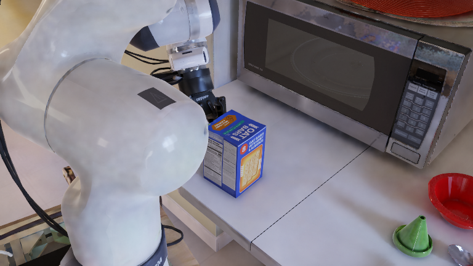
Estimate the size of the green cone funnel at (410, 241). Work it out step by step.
Physical size ≈ 5.9 cm
Edges: (397, 248), (427, 233)
Size in pixels = √((427 - 397)² + (248 - 233)²) = 34 px
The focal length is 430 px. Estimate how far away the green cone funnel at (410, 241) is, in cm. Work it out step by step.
Distance from the camera = focal length · physical size / size in pixels = 430 · 5.9 / 34 = 74.6 cm
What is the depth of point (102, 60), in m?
0.41
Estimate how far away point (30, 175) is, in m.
1.98
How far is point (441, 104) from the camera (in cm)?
82.8
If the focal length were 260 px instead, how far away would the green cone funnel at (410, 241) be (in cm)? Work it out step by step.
Distance from the camera = focal length · physical size / size in pixels = 260 · 5.9 / 34 = 45.1 cm
